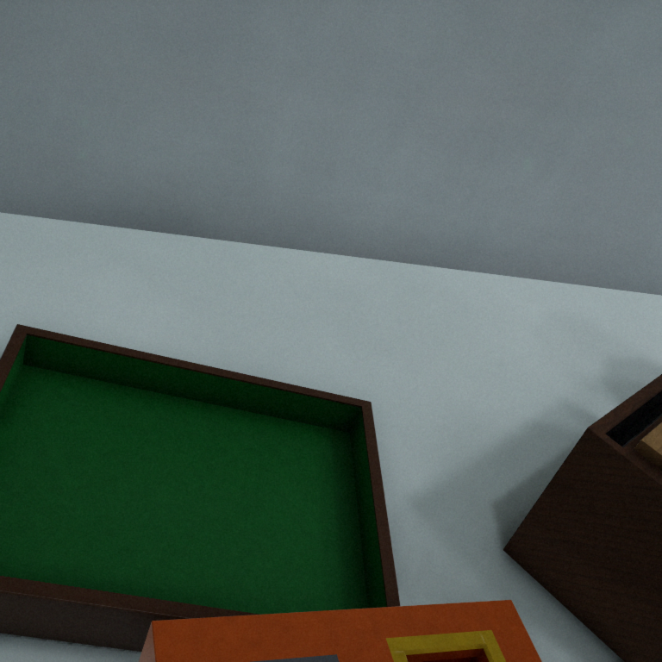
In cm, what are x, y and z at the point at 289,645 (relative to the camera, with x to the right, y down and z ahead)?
(-1.2, 9.3, 22.9)

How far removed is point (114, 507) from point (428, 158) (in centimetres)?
33.7

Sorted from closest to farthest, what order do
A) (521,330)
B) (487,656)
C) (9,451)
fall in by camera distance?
(487,656)
(9,451)
(521,330)

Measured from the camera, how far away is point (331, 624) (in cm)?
23.9

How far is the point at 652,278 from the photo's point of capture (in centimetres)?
69.4

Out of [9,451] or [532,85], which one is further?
[532,85]

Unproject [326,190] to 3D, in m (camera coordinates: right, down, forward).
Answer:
(-0.003, -0.097, 0.534)

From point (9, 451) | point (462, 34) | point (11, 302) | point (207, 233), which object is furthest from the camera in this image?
point (207, 233)

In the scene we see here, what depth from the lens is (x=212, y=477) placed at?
34.7cm

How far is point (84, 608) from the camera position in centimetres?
25.9

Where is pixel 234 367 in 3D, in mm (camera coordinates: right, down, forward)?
(-53, 20, 423)

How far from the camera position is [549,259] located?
0.640m

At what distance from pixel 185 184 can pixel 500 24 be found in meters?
0.227

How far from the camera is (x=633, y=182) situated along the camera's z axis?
614 millimetres

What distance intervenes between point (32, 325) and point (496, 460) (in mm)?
261

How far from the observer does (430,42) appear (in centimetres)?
48.8

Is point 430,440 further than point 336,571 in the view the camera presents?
Yes

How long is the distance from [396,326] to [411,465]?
0.131 meters

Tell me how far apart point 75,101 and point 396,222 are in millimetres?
237

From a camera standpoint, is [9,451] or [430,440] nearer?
[9,451]

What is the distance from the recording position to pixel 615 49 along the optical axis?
1.743 ft

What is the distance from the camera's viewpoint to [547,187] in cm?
59.1

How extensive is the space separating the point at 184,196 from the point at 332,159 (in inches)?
3.99
